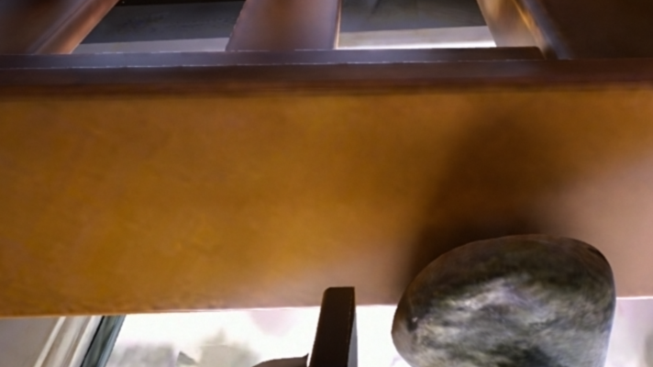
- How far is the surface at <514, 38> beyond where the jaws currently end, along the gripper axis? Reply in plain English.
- For the fingertips to be even with the surface at <514, 38>, the arm must advance 108 mm.
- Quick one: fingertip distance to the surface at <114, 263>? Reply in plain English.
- The surface at <114, 263> sits 97 mm from the gripper's fingertips.
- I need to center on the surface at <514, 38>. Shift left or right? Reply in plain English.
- Relative to my fingers, the surface at <514, 38> is on my right.
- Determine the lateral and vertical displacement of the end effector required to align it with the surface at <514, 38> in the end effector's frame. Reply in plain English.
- To center the surface at <514, 38> on the tool axis, the gripper moves 18 mm right and 57 mm up.
